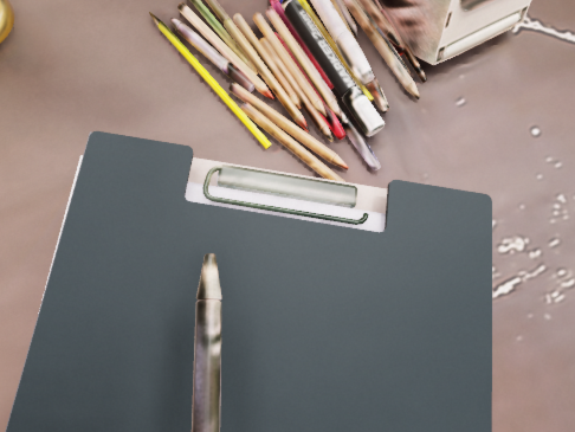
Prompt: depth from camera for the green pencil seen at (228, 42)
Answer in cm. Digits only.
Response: 29.0

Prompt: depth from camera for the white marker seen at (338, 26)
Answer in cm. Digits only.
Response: 30.2

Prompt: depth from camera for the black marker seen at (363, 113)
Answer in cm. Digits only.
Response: 27.8

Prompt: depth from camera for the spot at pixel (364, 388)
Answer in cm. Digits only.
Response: 16.0

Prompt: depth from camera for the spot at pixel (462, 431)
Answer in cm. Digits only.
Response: 16.3

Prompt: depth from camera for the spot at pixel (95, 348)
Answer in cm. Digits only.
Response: 14.0

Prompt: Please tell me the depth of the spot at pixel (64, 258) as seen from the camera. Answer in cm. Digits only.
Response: 14.8

